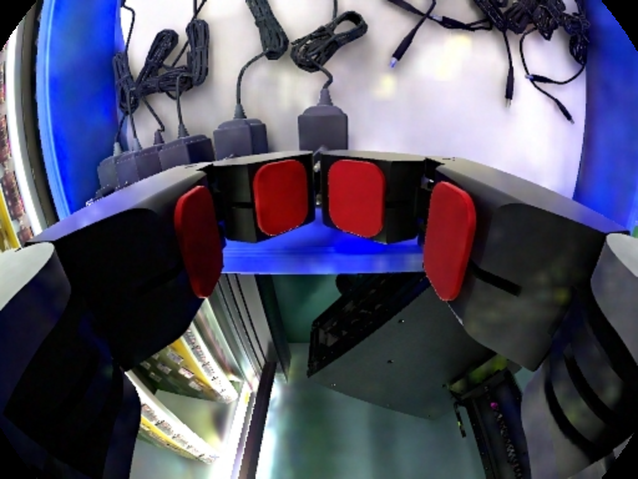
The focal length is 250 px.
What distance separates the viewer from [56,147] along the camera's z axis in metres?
0.14

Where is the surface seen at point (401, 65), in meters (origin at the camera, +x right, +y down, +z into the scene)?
(0.077, -0.161, 0.189)

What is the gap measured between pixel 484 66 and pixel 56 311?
0.32 meters

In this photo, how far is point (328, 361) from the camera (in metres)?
0.49

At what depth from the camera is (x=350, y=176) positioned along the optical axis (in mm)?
110

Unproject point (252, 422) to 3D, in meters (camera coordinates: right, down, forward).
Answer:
(-0.192, 0.525, 0.585)

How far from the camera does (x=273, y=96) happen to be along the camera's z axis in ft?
0.69

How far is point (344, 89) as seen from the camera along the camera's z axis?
204 mm

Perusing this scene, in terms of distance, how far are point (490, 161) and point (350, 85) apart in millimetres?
167

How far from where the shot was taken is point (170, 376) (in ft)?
2.13

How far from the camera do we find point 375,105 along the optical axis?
0.687ft

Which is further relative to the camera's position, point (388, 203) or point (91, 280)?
point (388, 203)

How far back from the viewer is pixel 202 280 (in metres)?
0.07

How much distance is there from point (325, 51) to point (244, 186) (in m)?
0.14

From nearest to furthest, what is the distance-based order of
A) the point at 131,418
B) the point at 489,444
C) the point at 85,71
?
1. the point at 131,418
2. the point at 85,71
3. the point at 489,444

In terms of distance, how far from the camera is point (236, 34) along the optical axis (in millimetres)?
180

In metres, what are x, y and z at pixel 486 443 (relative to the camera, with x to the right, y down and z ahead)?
(0.376, 0.457, 0.352)

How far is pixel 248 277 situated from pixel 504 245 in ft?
2.07

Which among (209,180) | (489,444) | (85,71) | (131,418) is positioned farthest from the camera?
(489,444)

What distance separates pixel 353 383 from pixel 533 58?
658mm

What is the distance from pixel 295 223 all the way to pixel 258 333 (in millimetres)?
689
